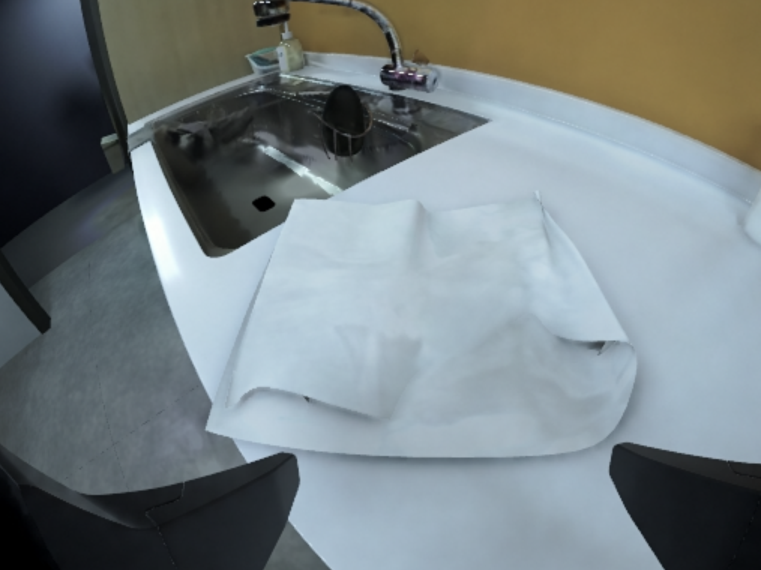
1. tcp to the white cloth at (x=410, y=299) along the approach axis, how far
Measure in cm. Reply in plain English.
The fingertips would draw level with the white cloth at (x=410, y=299) after a forward move of 16.1 centimetres.
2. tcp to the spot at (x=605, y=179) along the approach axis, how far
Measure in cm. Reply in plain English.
The fingertips would draw level with the spot at (x=605, y=179) after a forward move of 30.7 centimetres.
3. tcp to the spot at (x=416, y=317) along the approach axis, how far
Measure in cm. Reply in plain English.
The fingertips would draw level with the spot at (x=416, y=317) after a forward move of 15.3 centimetres.
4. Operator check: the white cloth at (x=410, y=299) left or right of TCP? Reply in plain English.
The white cloth at (x=410, y=299) lies to the gripper's left.
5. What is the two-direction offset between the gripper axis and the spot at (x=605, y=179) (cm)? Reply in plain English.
The in-plane displacement from the gripper axis to the spot at (x=605, y=179) amounts to 21.5 centimetres to the right and 16.8 centimetres up.
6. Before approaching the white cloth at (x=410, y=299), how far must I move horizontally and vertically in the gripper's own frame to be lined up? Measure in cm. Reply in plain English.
To center the white cloth at (x=410, y=299) on the tool axis, the gripper moves 2.1 centimetres to the left and 3.7 centimetres up.
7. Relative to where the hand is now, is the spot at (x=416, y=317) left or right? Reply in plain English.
Relative to the gripper, the spot at (x=416, y=317) is on the left.
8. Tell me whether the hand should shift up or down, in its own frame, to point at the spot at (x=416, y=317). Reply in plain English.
In the gripper's frame, pointing straight at the spot at (x=416, y=317) requires the gripper to move up.
